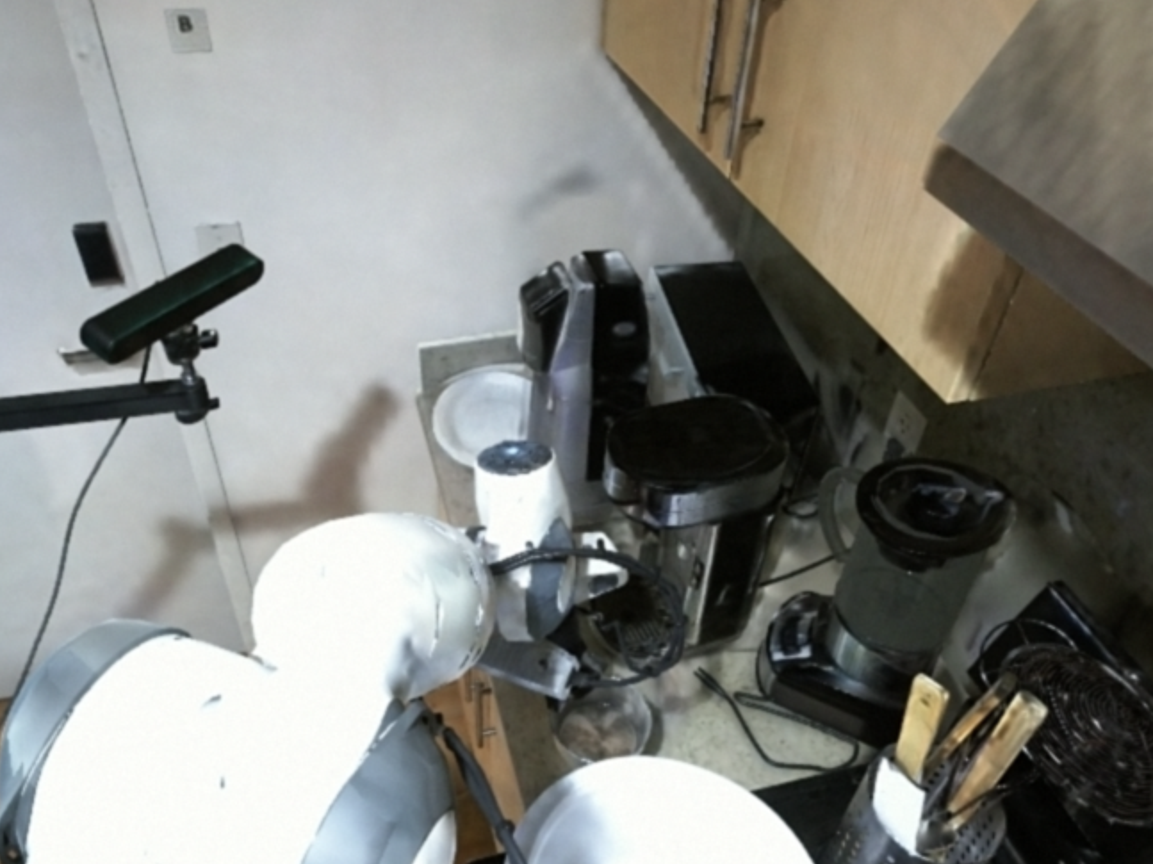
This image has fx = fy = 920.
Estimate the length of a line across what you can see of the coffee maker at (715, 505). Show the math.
Real size ≈ 27.8 cm
Opposite edges: (666, 402), (757, 590)
Apparent size = √((757 − 666)² + (590 − 402)²) = 209 px
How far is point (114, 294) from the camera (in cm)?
157.2
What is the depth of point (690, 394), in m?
1.347
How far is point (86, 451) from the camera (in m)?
1.759
